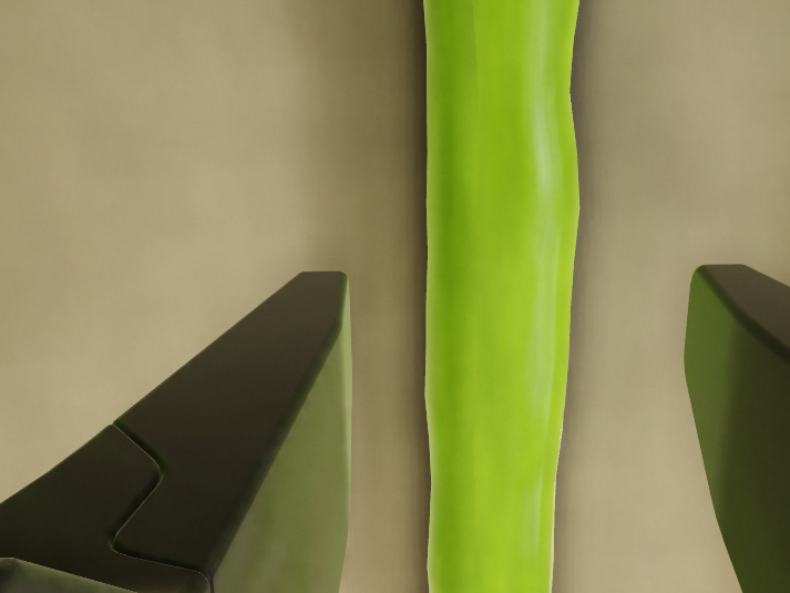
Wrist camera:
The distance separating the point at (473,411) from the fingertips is 0.03 meters.
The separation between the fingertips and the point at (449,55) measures 0.03 meters.
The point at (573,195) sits 0.03 meters from the gripper's fingertips.
